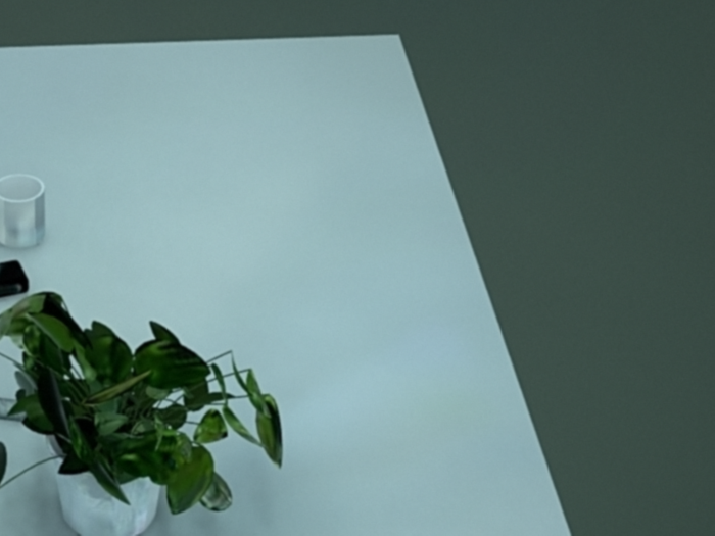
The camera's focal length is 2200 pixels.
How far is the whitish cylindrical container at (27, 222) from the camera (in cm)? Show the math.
True size ≈ 11.4 cm
Edges: (18, 173), (20, 248)
Size in pixels = √((20 − 18)² + (248 − 173)²) = 75 px
Distance from the camera = focal length × true size ÷ size in pixels = 2200 × 11.4 ÷ 75 = 334.4 cm
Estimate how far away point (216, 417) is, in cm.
263.2
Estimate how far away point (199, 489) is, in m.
2.67
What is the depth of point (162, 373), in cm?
263.5
